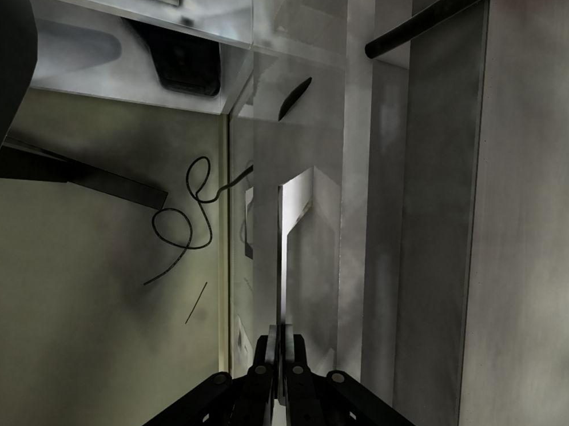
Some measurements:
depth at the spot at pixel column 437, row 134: 12 cm
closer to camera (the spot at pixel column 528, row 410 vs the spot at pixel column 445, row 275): the spot at pixel column 445, row 275
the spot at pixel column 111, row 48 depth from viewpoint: 70 cm
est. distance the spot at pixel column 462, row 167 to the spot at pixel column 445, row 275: 5 cm
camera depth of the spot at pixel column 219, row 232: 96 cm
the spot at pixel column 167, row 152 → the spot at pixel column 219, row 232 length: 35 cm
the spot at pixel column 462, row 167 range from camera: 11 cm
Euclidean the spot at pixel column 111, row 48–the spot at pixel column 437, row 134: 94 cm
